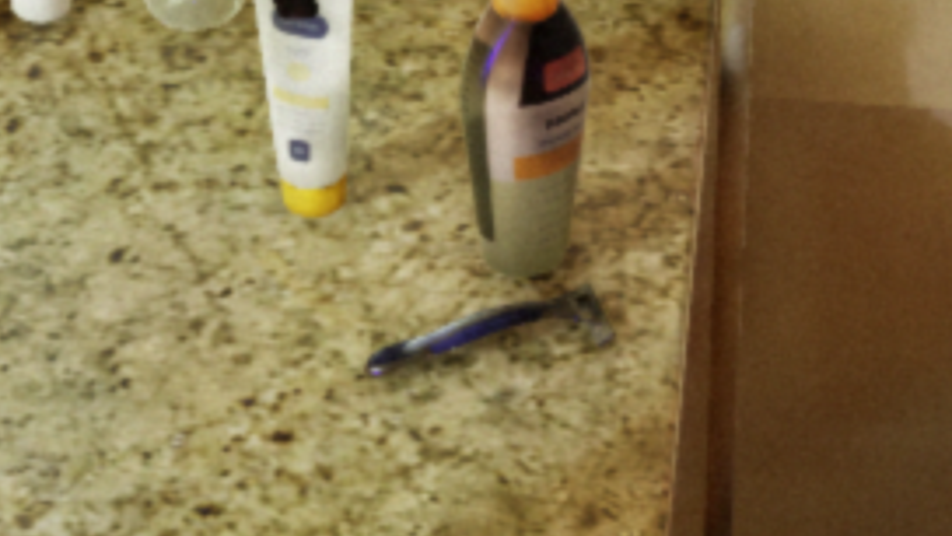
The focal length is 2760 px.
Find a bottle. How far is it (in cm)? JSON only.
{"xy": [530, 229], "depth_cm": 142.4}
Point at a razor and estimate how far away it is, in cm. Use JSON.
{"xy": [575, 306], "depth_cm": 140.7}
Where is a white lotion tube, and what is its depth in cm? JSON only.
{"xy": [295, 106], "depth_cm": 144.5}
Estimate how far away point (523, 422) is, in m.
1.369
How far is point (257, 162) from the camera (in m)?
1.526
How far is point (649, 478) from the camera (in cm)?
133.8
